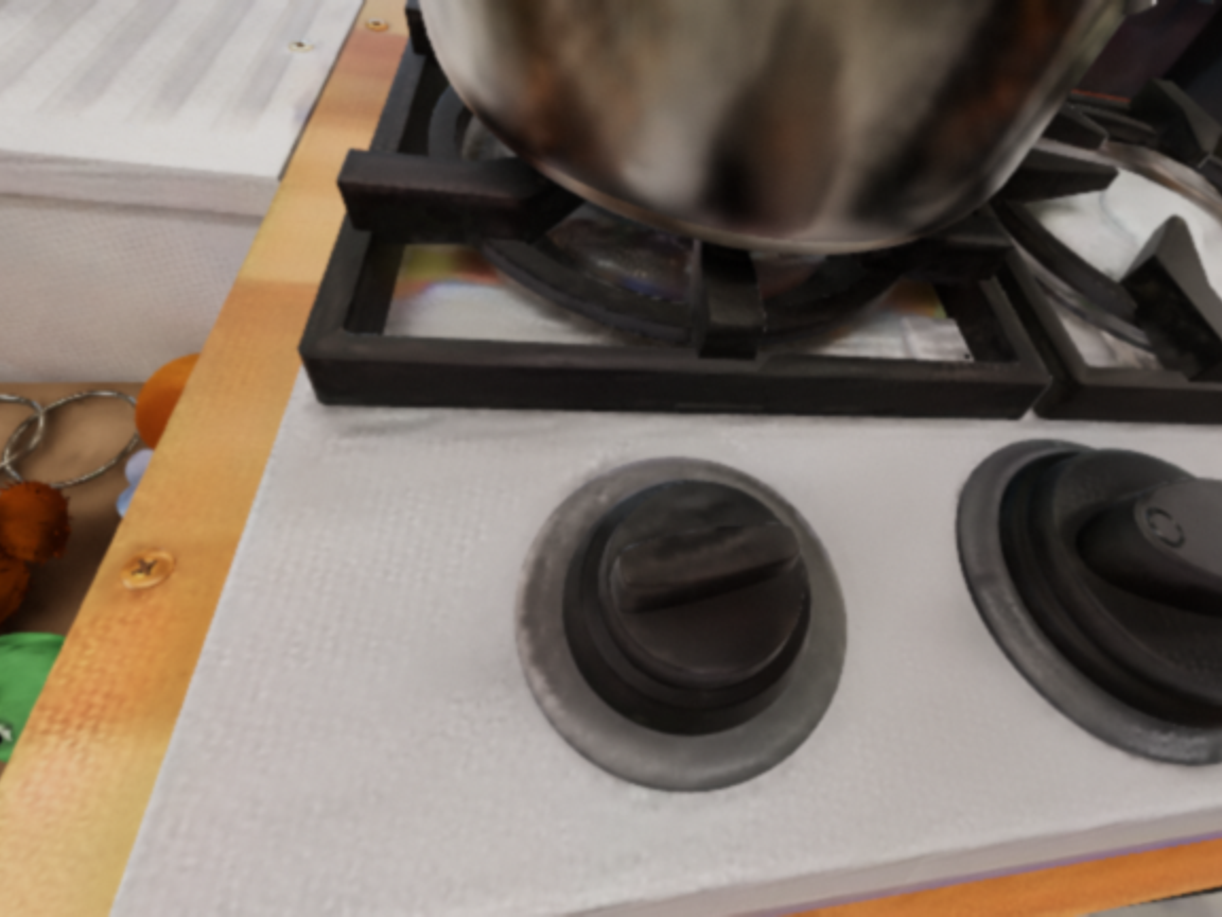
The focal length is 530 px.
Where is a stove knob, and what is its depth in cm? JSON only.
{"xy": [1148, 533], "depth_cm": 7.5}
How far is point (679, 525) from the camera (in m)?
0.07
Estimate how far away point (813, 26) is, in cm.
5.7
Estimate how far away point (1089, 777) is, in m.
0.08
